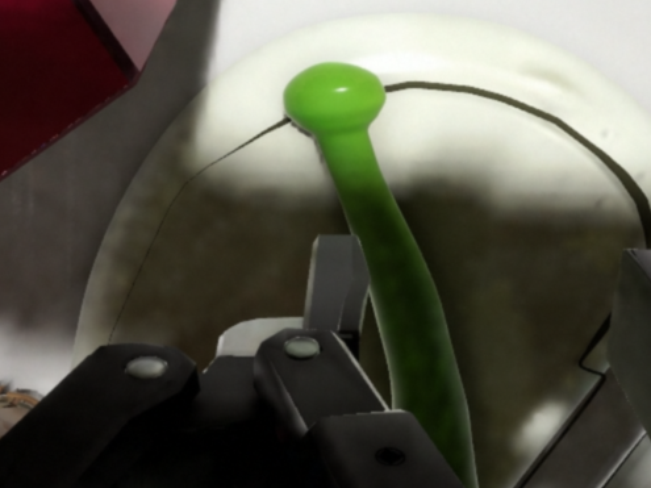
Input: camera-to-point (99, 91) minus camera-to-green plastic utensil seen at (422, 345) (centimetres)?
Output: -15.6 centimeters.
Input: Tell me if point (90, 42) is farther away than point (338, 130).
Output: No.
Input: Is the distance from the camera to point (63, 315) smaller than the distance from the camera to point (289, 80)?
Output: No.
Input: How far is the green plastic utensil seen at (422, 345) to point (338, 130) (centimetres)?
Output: 5.7 centimeters.
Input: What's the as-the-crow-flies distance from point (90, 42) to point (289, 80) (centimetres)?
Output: 13.7 centimeters.
